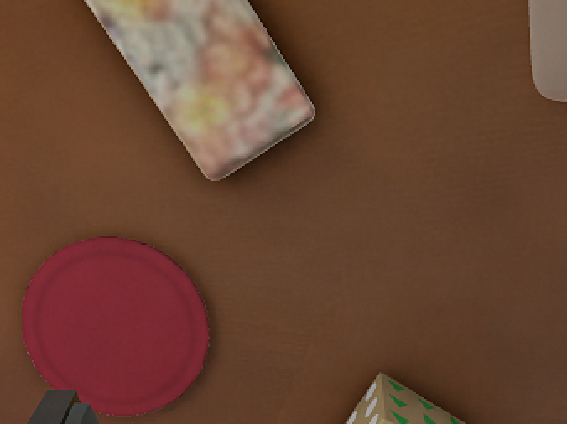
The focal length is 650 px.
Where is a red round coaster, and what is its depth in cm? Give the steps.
Position in the image: (83, 310)
Edge pixels: (31, 279), (201, 371)
Apparent size = sqrt((201 - 31)^2 + (371 - 279)^2) = 193 px
True size: about 9.1 cm
Distance = focal length * true size / apparent size = 650 * 9.1 / 193 = 30.6 cm
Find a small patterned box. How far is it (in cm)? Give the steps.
Position in the image: (247, 111)
Edge pixels: (137, 76), (248, 0)
Apparent size = sqrt((248 - 137)^2 + (76 - 0)^2) = 135 px
True size: about 5.6 cm
Distance = focal length * true size / apparent size = 650 * 5.6 / 135 = 27.0 cm
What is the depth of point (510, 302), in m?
0.313
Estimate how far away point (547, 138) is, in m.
0.296
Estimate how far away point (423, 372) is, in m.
0.321
